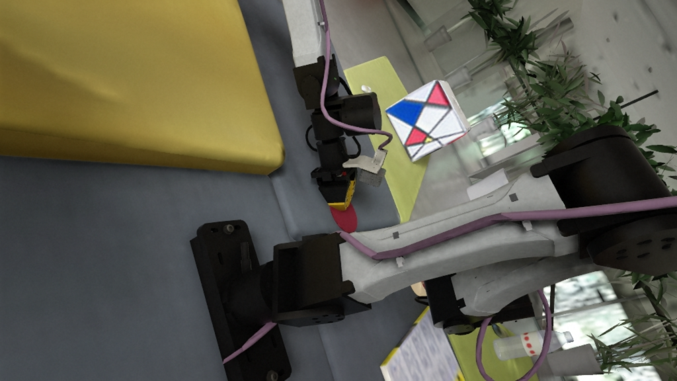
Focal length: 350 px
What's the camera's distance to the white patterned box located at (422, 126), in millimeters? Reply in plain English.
I'd estimate 1191 mm.
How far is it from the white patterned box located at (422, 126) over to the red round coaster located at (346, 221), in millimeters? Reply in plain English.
Looks like 616 mm.
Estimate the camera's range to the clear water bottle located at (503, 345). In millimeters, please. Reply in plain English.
I'd say 1092 mm.
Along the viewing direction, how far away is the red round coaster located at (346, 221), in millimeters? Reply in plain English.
The camera is 718 mm from the red round coaster located at (346, 221).
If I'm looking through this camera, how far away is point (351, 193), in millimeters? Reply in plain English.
Looks like 711 mm.
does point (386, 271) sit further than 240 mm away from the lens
Yes.
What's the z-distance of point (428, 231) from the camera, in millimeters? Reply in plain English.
About 307 mm.
